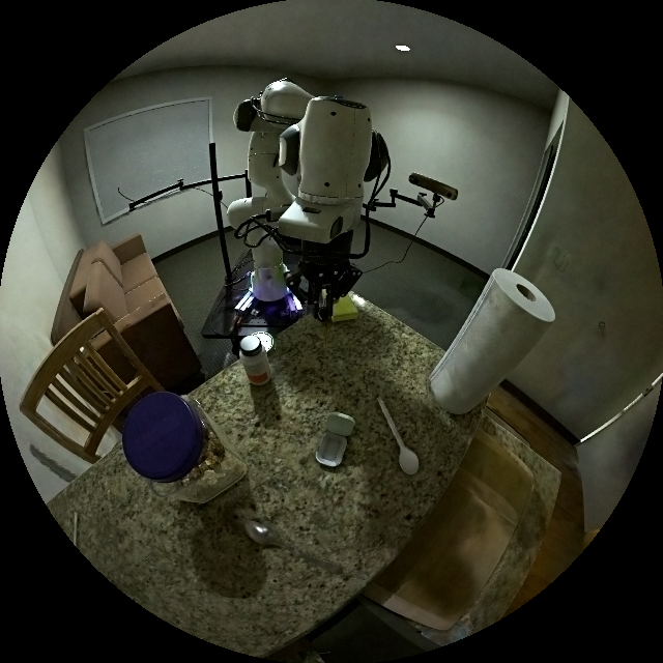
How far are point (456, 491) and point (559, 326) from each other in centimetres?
149.2

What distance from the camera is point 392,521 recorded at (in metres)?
0.280

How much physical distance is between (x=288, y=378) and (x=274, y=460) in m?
0.172

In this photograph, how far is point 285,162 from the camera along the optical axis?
251 mm

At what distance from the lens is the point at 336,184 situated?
230 millimetres

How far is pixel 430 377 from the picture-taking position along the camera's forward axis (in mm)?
475

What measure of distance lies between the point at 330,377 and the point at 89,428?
90.8 cm

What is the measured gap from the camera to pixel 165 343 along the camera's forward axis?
3.580ft

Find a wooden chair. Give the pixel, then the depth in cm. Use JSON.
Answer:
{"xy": [92, 327], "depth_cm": 44.0}

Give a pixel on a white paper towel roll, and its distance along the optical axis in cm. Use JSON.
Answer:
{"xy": [506, 301], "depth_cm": 25.5}

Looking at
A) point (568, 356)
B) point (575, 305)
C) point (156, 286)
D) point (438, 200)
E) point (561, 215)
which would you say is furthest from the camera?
point (156, 286)

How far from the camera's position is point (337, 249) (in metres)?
0.300

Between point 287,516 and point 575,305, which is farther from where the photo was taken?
point 575,305

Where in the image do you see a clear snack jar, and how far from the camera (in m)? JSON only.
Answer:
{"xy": [203, 485], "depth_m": 0.228}

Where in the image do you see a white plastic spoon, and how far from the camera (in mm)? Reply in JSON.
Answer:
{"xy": [410, 460], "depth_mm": 345}

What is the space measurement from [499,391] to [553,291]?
965 mm

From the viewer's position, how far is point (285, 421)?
399 mm

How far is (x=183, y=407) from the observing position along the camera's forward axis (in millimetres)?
223

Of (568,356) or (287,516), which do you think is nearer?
(287,516)

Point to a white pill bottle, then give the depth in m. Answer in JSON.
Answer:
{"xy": [260, 375], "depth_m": 0.420}

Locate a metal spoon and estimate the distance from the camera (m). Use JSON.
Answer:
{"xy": [264, 537], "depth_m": 0.239}

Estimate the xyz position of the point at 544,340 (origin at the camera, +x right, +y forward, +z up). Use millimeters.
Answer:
(1535, 1158, -63)

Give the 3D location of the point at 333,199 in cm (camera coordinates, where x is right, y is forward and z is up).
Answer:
(0.2, 24.1, 15.5)
